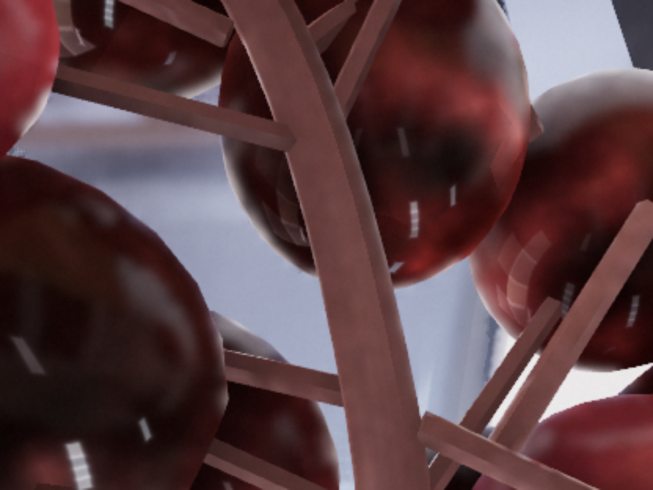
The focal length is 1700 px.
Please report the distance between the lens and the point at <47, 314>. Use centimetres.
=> 7.4 cm
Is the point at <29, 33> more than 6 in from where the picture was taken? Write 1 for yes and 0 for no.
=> 0
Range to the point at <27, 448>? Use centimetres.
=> 7.4 cm
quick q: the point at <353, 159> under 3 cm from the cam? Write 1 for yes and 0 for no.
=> 0
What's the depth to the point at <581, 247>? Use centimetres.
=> 9.8 cm
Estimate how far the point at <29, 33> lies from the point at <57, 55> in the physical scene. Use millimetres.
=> 4 mm
